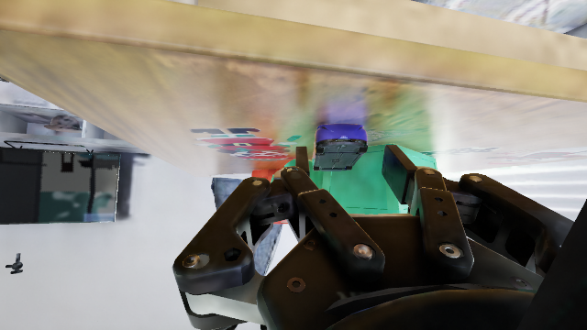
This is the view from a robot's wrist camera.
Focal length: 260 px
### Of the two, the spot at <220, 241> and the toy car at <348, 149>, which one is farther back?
the toy car at <348, 149>

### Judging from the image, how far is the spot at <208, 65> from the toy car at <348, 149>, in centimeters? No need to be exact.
around 10 cm

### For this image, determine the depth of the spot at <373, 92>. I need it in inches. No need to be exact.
around 4 in

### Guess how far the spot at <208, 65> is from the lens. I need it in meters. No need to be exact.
around 0.09 m

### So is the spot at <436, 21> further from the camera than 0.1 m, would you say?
yes

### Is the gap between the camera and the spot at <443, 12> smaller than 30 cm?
yes

